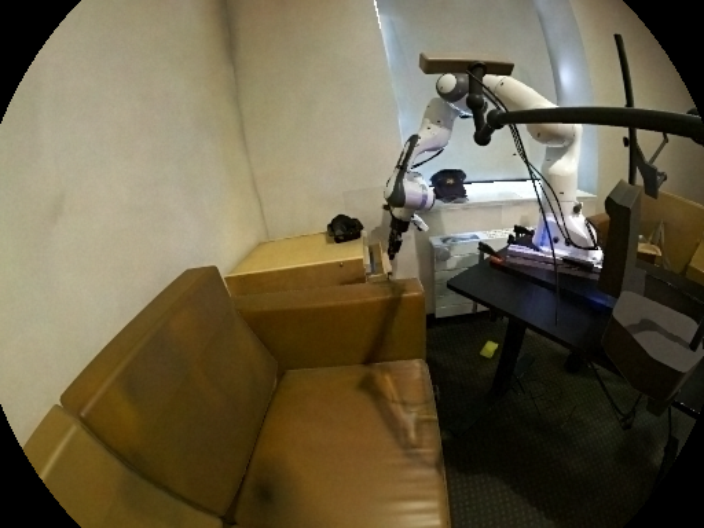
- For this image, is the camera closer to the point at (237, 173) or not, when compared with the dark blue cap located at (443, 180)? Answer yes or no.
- yes
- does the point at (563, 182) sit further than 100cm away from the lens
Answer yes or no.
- no
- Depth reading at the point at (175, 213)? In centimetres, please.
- 69.3cm
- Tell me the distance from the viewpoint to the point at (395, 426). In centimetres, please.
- 56.7cm
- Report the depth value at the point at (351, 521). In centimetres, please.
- 35.7cm
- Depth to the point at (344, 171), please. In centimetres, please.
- 123.2cm
